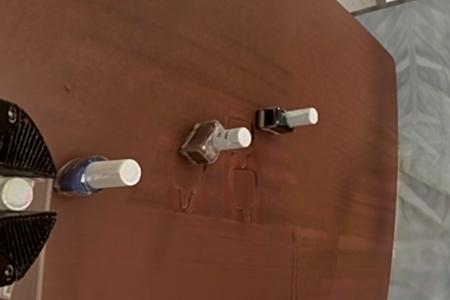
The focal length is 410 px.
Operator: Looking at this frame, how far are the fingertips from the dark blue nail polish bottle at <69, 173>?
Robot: The dark blue nail polish bottle at <69, 173> is 78 mm away.
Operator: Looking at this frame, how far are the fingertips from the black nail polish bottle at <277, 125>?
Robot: The black nail polish bottle at <277, 125> is 282 mm away.
